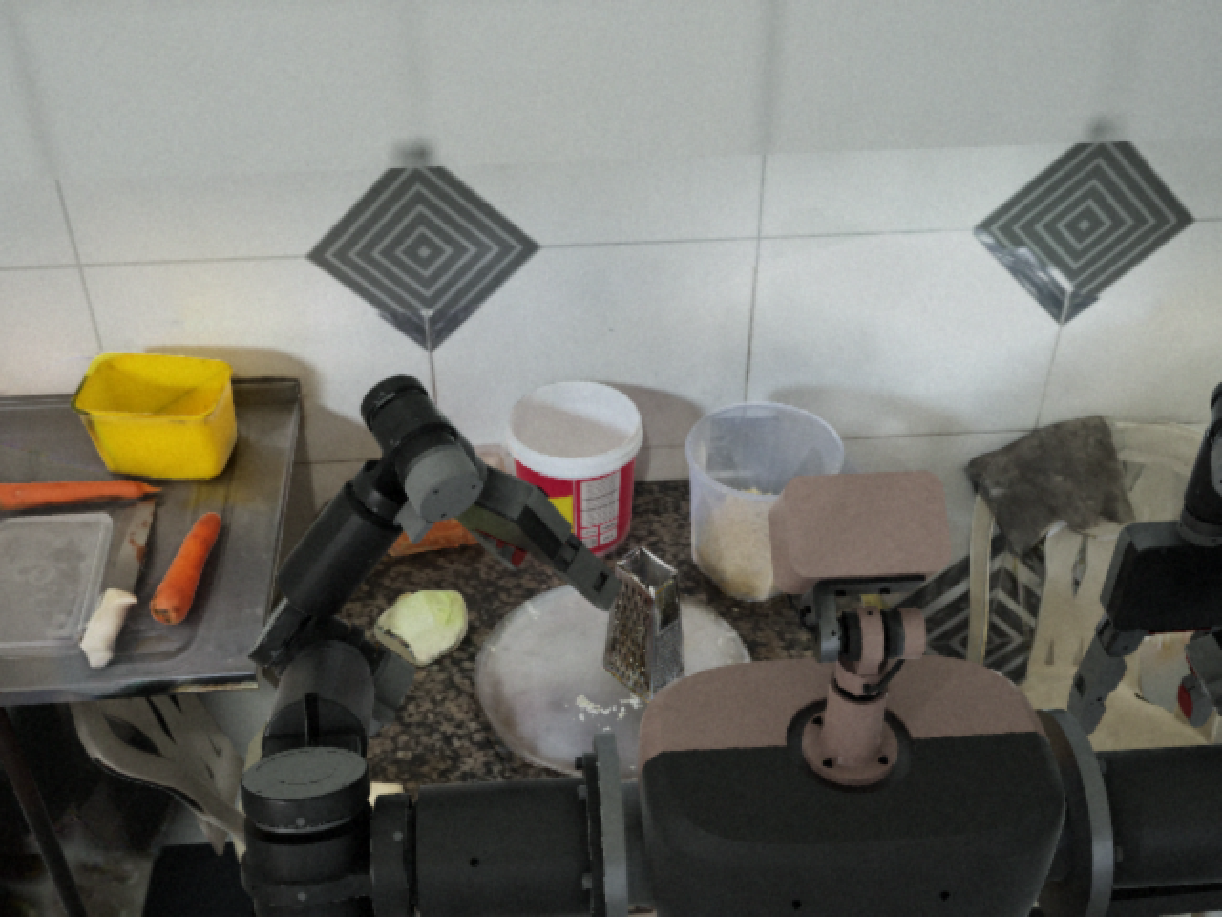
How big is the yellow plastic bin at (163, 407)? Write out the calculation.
Real size ≈ 19.6 cm
Opposite edges: (74, 411), (234, 419)
Size in pixels = √((234 − 74)² + (419 − 411)²) = 160 px
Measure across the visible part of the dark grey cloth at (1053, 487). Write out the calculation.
Real size ≈ 19.4 cm
Opposite edges: (996, 505), (1124, 466)
Size in pixels = √((1124 − 996)² + (505 − 466)²) = 134 px
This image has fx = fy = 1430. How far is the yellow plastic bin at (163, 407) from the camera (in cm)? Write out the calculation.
Distance from the camera = focal length × real size / size in pixels = 1430 × 19.6 / 160 = 175.2 cm
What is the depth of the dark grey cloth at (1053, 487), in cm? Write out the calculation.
Distance from the camera = focal length × real size / size in pixels = 1430 × 19.4 / 134 = 207.0 cm
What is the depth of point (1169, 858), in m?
1.049
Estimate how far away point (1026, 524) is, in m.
2.161
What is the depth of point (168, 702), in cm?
200.5
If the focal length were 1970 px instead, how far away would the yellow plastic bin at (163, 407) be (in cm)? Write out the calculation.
Distance from the camera = focal length × real size / size in pixels = 1970 × 19.6 / 160 = 241.3 cm
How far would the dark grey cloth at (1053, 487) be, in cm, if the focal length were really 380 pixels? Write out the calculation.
Distance from the camera = focal length × real size / size in pixels = 380 × 19.4 / 134 = 55.0 cm
